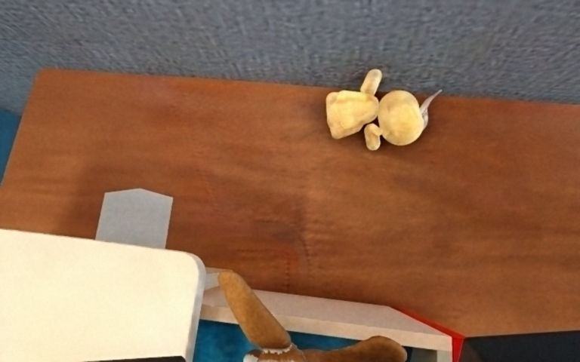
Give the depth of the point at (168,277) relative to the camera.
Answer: 11.4 cm
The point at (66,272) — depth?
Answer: 11.5 cm
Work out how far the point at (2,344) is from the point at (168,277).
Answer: 5.9 cm
